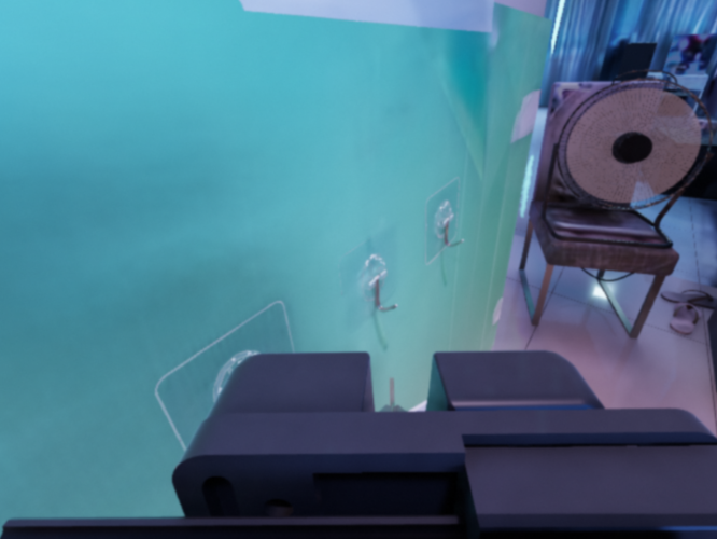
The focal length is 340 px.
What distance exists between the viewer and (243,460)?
0.128 ft

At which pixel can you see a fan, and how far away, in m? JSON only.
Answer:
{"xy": [645, 149], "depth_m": 1.123}

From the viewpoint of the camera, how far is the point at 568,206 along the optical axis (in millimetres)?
1511

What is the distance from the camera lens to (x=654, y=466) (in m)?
0.035

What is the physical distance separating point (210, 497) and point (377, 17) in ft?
0.597

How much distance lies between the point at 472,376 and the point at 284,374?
0.025 m

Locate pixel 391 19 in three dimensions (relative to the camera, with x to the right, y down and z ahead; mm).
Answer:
(17, -126, 156)

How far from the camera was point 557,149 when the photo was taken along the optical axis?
1303 millimetres

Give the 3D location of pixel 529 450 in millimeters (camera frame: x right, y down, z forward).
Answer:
(19, 19, 38)

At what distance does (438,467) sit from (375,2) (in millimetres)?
180

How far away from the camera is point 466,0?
0.659 ft

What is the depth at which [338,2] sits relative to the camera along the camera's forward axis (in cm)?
13.0

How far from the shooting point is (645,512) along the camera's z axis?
3.2cm

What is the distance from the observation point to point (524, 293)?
1713 millimetres

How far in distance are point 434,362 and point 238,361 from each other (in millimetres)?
121
